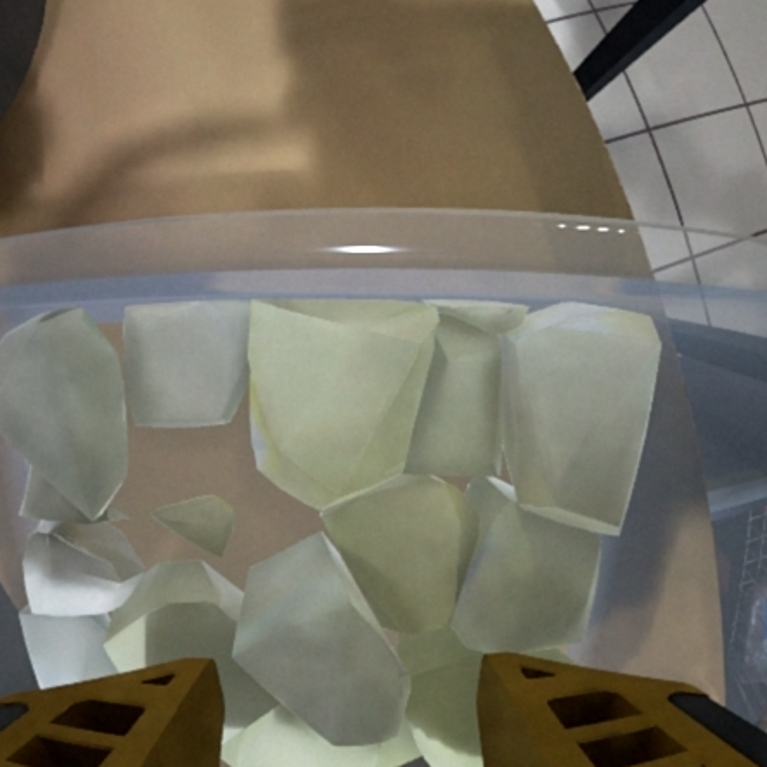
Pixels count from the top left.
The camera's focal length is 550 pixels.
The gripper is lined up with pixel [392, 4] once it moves 0.9 cm right and 12.1 cm up.
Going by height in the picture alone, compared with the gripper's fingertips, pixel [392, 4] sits higher.
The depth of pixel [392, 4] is 9.4 cm.
